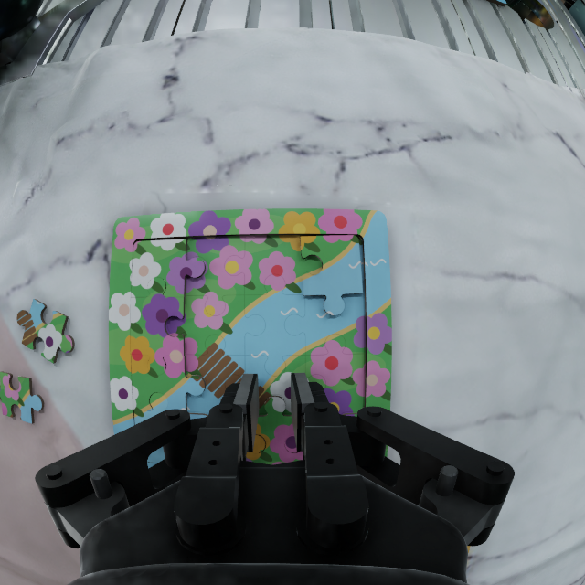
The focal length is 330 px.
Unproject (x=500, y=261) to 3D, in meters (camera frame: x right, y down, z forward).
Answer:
(0.127, -0.019, 0.174)

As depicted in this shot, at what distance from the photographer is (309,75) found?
18.2 centimetres

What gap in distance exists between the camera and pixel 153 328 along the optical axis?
0.157 metres

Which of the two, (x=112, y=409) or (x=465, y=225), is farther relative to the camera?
(x=465, y=225)

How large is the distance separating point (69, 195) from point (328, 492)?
0.209 metres

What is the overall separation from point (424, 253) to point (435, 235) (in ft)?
0.045

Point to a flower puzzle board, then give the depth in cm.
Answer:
(272, 316), 16.3 cm

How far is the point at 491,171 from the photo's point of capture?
18.0 cm

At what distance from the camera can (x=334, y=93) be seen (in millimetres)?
181

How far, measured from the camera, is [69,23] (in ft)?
0.587

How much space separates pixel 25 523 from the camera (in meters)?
0.141

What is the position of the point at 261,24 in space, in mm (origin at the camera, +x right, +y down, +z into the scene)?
(-19, -199, 187)

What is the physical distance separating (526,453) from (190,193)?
267mm

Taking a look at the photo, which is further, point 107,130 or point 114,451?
point 107,130

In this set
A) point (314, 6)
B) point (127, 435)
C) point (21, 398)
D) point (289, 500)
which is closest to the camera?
point (289, 500)

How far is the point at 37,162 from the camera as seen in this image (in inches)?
6.54

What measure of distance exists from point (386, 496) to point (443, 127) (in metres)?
0.205

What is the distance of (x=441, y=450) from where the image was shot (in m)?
0.081
